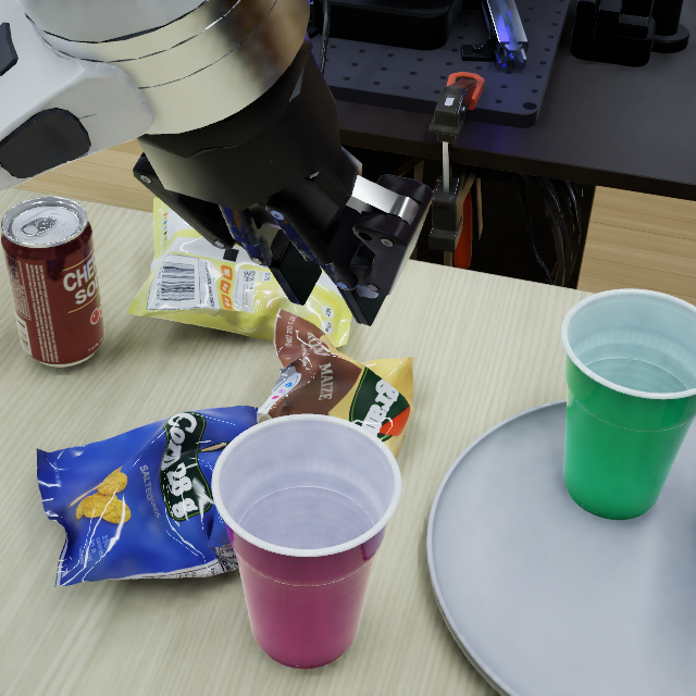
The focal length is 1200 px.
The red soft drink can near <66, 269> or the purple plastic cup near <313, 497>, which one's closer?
The purple plastic cup

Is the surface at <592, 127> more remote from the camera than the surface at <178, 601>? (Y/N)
Y

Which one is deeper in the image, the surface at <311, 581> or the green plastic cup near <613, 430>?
The green plastic cup near <613, 430>

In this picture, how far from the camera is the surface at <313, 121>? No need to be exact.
Around 44 cm

